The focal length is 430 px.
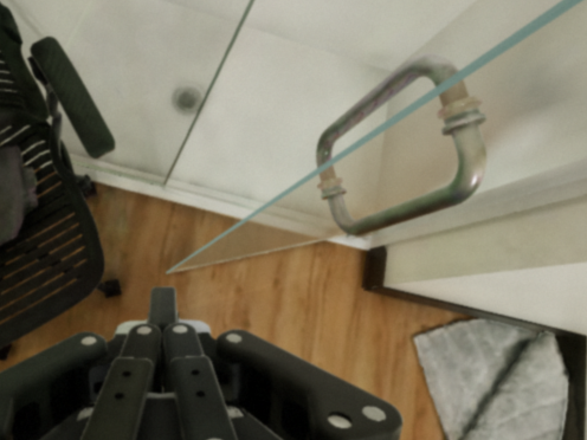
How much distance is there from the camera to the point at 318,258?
162.6 centimetres

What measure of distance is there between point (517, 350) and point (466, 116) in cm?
171.0

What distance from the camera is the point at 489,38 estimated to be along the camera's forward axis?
148.2cm

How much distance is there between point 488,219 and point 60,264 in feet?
3.475

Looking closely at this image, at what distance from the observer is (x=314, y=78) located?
1774mm

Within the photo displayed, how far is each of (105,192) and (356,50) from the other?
3.624 feet

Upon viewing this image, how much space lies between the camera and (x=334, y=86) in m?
1.803

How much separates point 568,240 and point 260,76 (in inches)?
42.33

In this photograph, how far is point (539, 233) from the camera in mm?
1145

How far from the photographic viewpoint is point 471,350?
1787 mm

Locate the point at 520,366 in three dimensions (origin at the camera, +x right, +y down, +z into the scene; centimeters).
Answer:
(73.6, 52.0, 178.1)

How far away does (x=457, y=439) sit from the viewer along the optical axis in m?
1.683

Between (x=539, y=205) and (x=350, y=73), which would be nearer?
(x=539, y=205)

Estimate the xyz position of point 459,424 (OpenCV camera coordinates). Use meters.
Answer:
(0.533, 0.720, 1.701)

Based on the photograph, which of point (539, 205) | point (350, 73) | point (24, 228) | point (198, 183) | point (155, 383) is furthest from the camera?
point (350, 73)

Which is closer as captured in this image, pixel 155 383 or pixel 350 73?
pixel 155 383

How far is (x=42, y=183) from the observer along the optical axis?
858 mm
